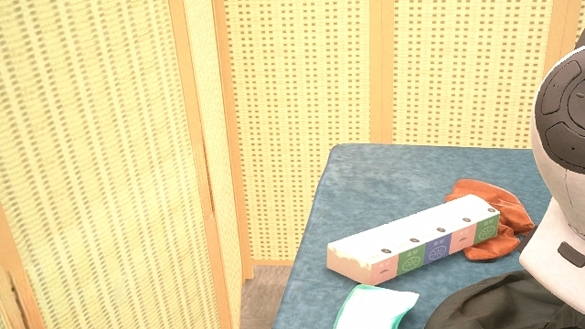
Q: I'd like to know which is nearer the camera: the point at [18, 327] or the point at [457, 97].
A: point at [18, 327]
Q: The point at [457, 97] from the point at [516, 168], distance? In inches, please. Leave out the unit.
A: 18.4
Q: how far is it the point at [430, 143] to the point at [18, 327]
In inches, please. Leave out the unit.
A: 47.6
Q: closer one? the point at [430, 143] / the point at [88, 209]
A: point at [88, 209]
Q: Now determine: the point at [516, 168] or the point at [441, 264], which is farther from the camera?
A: point at [516, 168]
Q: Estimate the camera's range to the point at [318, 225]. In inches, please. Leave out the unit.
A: 44.2
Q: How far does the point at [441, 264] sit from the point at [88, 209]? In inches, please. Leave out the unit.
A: 25.8
